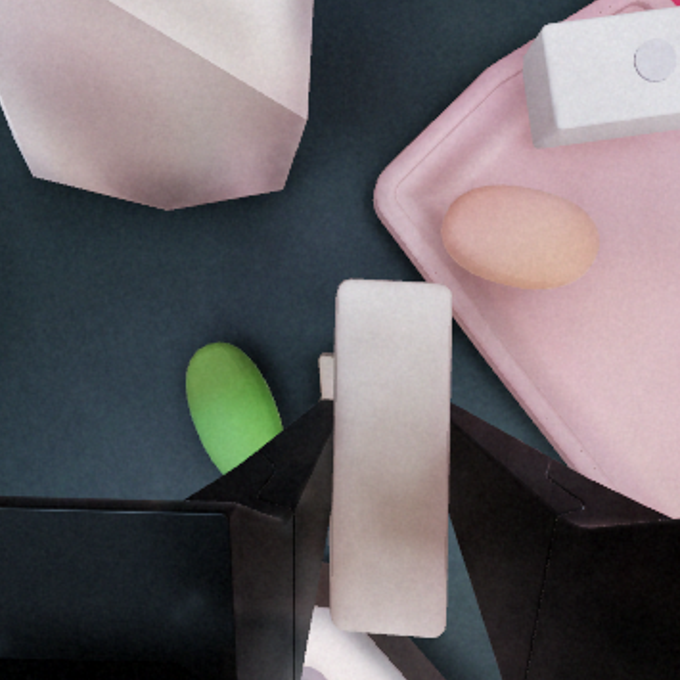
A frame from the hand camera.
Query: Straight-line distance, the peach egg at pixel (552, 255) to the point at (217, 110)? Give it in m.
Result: 0.118 metres.
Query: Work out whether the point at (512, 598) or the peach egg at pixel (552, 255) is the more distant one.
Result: The peach egg at pixel (552, 255).
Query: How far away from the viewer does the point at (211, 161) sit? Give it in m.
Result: 0.142 metres.
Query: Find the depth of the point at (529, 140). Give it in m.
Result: 0.175 metres.
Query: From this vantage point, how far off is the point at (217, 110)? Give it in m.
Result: 0.112 metres.
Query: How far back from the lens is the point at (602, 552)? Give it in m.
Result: 0.048 metres.
